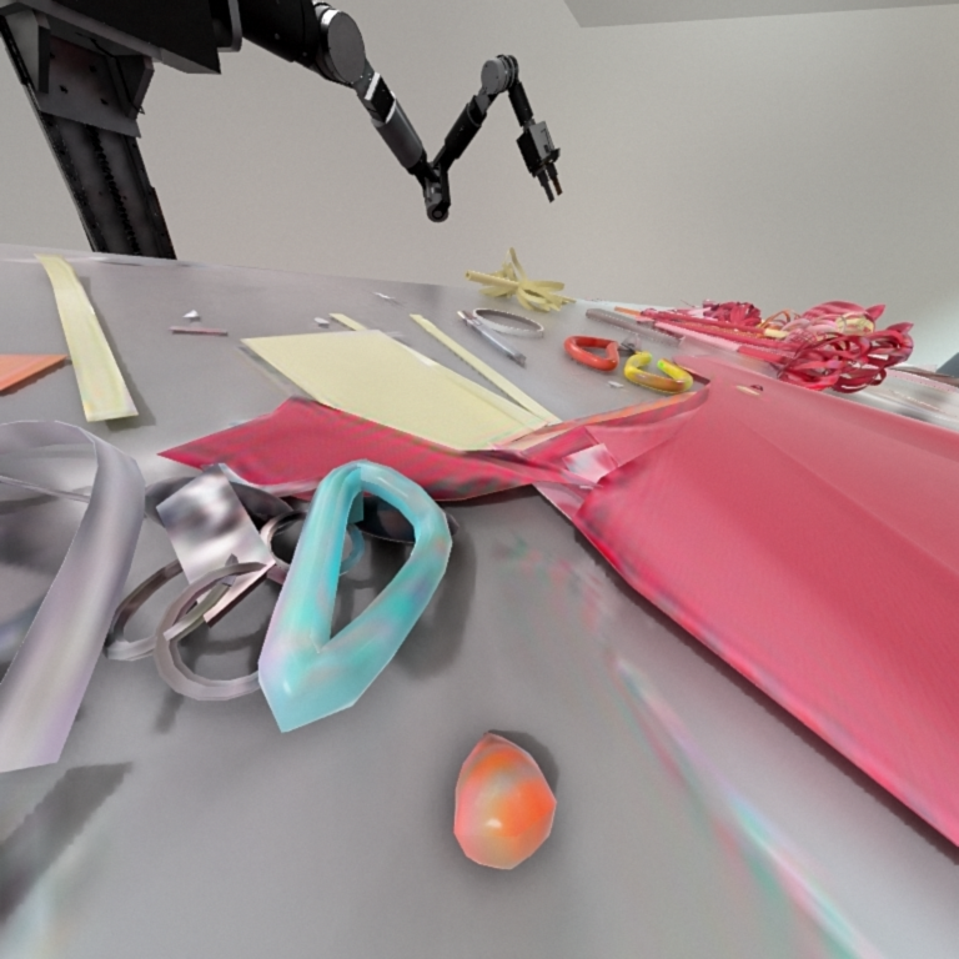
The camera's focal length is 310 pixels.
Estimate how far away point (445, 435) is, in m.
0.141
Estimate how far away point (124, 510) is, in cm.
6.3
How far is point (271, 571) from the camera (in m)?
0.062
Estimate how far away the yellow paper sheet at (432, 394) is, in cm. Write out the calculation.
Actual size ~ 16.6 cm
Opposite edges: (264, 337), (534, 430)
Apparent size = sqrt((534 - 264)**2 + (430 - 337)**2) = 286 px
Distance = focal length * actual size / apparent size = 310 * 16.6 / 286 = 18.0 cm
